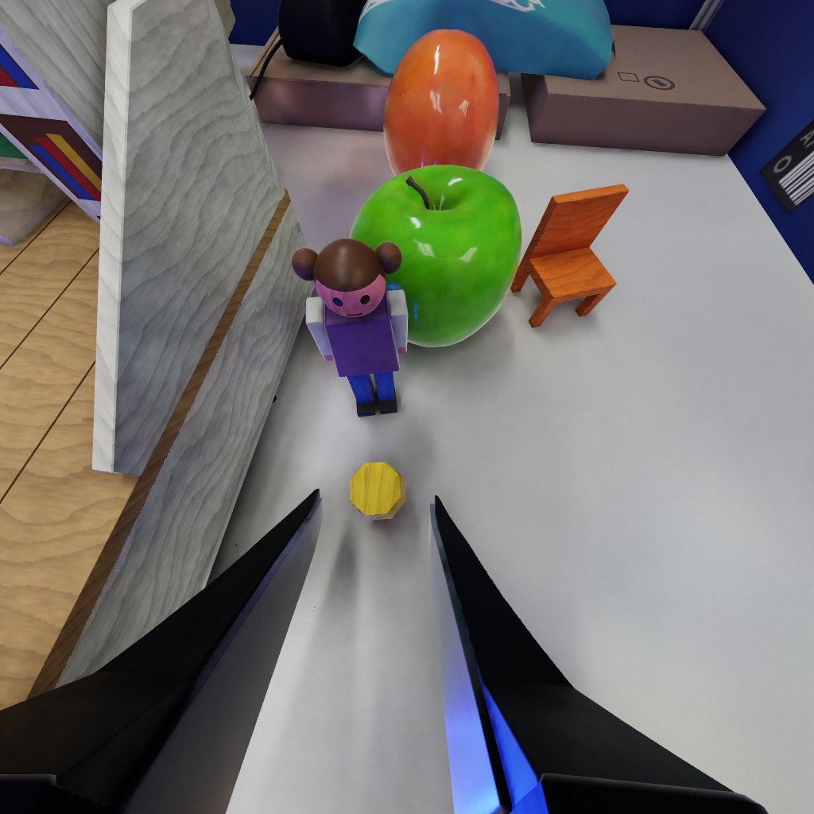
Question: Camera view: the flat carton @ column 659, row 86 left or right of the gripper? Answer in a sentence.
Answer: Pretty sure it's right.

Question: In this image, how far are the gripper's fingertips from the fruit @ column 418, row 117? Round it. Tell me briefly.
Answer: roughly 0.21 metres

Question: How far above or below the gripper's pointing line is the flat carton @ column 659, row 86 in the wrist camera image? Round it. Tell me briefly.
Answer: Target offset 0.22 metres up.

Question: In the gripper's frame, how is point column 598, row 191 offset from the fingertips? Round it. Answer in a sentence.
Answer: It's 0.10 metres right, 0.12 metres up and 0.09 metres forward.

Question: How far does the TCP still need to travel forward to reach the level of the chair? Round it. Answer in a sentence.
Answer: The chair is 0.10 metres ahead.

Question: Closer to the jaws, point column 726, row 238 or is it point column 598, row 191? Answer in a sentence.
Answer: Pretty sure it's point column 598, row 191.

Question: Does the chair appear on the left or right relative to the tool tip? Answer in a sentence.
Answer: For the chair, it's right.

